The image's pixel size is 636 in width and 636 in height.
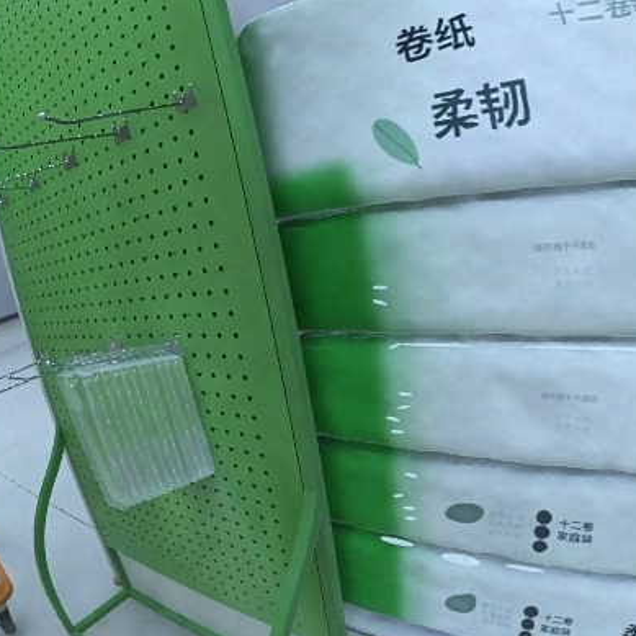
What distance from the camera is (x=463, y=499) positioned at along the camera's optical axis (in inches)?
19.77

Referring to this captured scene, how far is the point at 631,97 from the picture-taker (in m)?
0.32

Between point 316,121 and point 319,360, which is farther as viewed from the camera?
point 319,360

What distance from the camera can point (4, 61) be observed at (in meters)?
0.64

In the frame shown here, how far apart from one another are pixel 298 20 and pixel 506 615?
0.71 meters

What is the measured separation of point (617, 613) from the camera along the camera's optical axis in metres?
0.42

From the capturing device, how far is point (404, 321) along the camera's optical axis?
49.2cm

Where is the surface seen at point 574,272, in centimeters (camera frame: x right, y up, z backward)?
(21.9, 4.1, -38.8)

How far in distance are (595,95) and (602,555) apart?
428 mm

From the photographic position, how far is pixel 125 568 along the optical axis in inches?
38.69

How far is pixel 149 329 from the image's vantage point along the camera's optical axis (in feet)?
2.03

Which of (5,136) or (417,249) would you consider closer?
(417,249)

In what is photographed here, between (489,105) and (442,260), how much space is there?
0.483 feet

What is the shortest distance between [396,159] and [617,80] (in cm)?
21.2

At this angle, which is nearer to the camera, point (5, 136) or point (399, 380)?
point (399, 380)

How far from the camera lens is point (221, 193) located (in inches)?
19.34

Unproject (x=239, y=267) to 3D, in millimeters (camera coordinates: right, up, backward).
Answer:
(-80, 52, -508)
